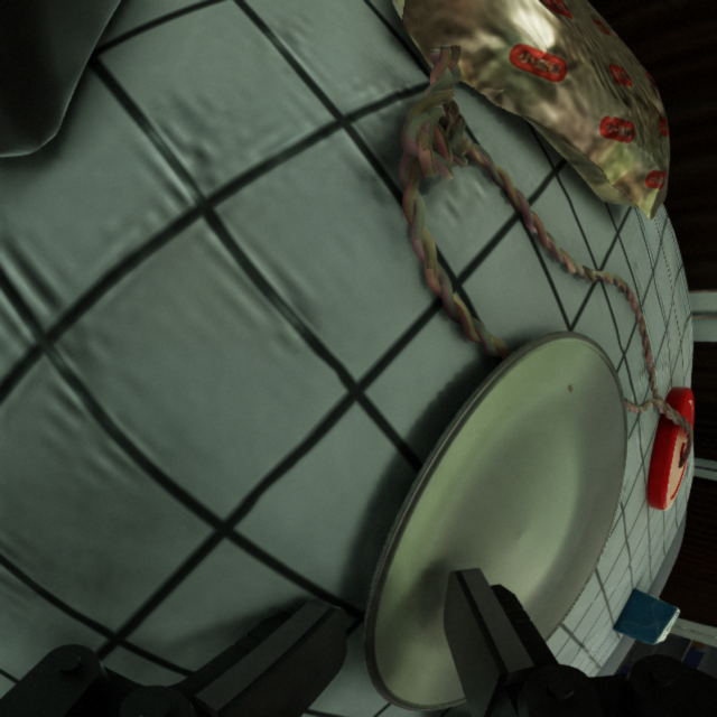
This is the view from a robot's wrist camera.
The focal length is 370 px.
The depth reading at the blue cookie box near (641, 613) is 20.3 centimetres.
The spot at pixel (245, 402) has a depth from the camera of 6.3 centimetres.
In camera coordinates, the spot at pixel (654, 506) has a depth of 18.8 centimetres.
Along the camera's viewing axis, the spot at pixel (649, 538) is 22.1 centimetres out.
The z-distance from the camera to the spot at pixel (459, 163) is 6.8 centimetres.
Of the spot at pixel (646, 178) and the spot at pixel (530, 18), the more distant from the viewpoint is the spot at pixel (646, 178).
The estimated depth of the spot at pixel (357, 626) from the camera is 7.7 centimetres.
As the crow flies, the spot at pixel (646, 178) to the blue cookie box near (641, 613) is 34.3 centimetres.
